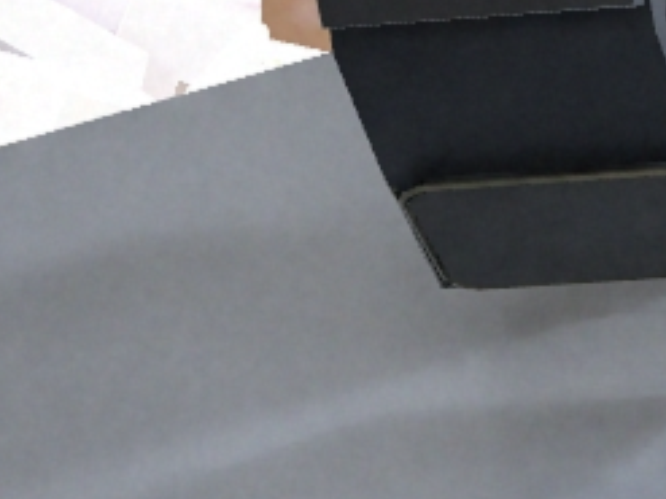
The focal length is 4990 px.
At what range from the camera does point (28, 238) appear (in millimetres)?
472

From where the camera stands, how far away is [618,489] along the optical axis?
417 mm

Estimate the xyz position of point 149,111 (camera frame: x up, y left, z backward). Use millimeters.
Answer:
(13, 18, -489)

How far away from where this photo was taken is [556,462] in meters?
0.422

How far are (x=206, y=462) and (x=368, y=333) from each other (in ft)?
0.074

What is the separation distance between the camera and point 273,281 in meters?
0.457

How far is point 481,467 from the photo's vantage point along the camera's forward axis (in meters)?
0.423

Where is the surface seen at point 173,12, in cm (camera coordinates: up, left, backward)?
(3.3, 2.2, -69.4)

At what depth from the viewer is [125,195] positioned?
0.476m

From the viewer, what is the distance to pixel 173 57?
69.8 centimetres

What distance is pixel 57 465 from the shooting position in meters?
0.436

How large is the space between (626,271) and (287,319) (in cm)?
4.4

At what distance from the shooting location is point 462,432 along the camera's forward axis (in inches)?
16.88

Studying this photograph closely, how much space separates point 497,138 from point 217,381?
5.4 centimetres

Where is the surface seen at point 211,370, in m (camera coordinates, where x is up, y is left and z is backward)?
(-0.011, 0.011, -0.445)
